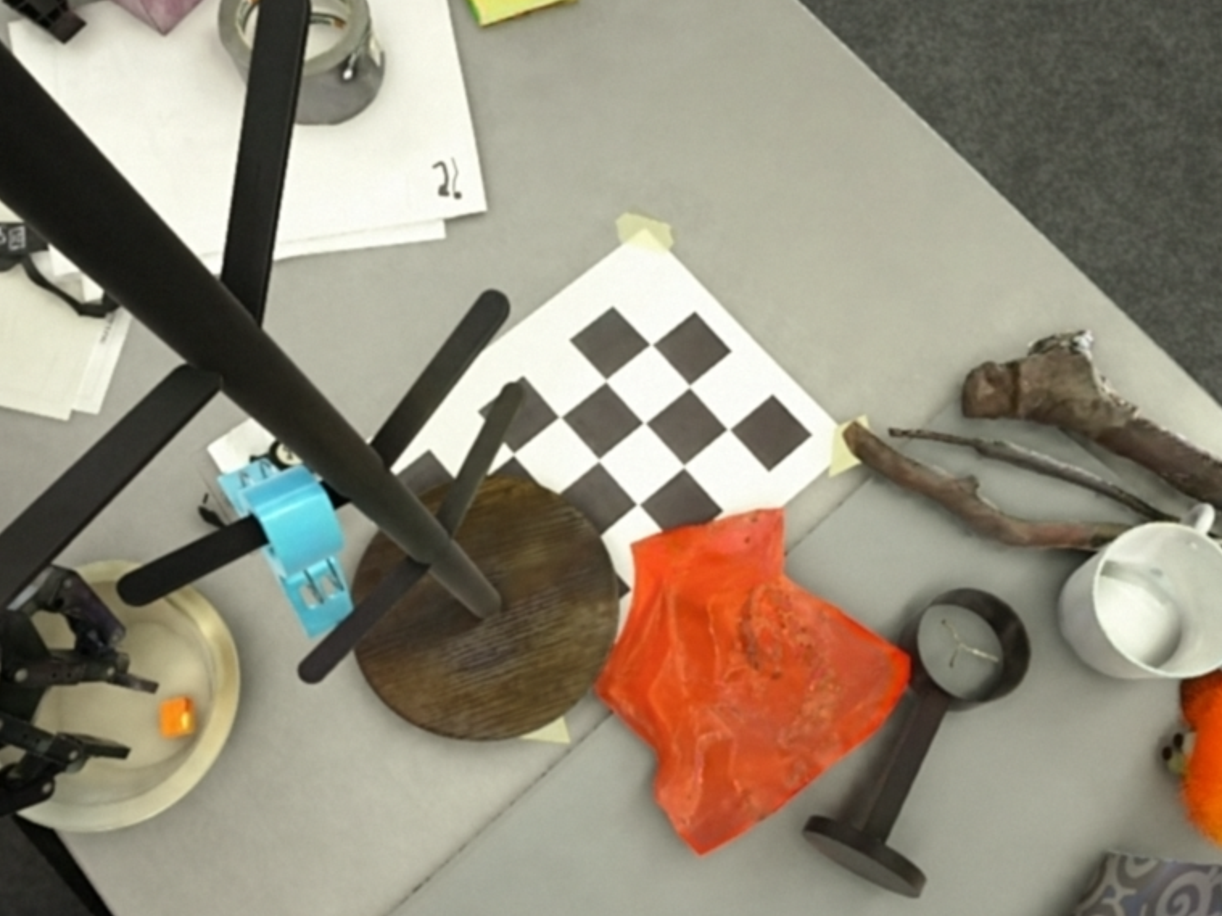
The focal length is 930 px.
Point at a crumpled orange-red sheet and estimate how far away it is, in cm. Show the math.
Pixel: (712, 638)
Edges: (630, 542), (818, 775)
Size in pixels = sqrt((818 - 630)^2 + (775 - 542)^2) = 299 px
Real size: about 18.7 cm
Depth = focal length * real size / size in pixels = 930 * 18.7 / 299 = 58.2 cm
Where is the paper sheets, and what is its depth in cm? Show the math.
Pixel: (7, 342)
Edges: (4, 406), (46, 290)
Size in pixels = sqrt((46 - 4)^2 + (406 - 290)^2) = 123 px
Real size: about 8.7 cm
Depth = focal length * real size / size in pixels = 930 * 8.7 / 123 = 65.8 cm
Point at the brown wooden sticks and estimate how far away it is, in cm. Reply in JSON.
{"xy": [1077, 400], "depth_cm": 60.1}
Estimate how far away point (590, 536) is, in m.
0.599
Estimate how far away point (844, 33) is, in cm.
159.1
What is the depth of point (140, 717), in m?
0.581
